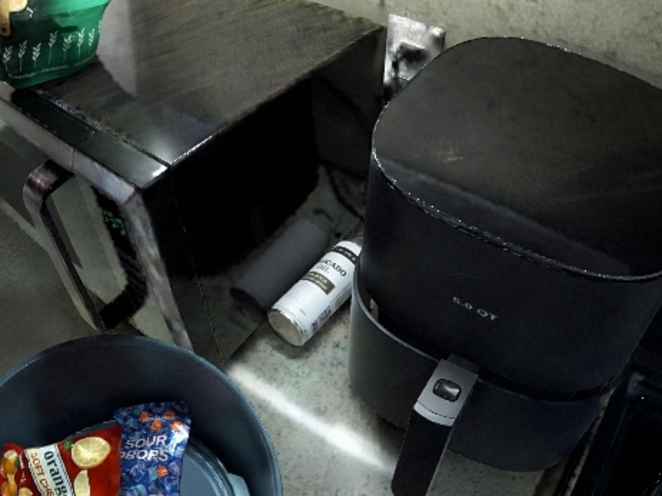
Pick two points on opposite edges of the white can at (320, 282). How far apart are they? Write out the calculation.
Real size ≈ 5.1 cm
Edge pixels: (308, 270), (341, 303)
Size in the image = √((341 − 308)² + (303 − 270)²) = 47 px
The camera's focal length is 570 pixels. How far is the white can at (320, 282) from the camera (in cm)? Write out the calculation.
Distance = focal length × real size ÷ size in the image = 570 × 5.1 ÷ 47 = 61.9 cm
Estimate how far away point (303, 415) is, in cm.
55.1
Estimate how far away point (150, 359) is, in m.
0.459
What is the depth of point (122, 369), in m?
0.464
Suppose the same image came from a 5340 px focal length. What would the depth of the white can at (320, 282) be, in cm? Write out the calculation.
Distance = focal length × real size ÷ size in the image = 5340 × 5.1 ÷ 47 = 579.4 cm
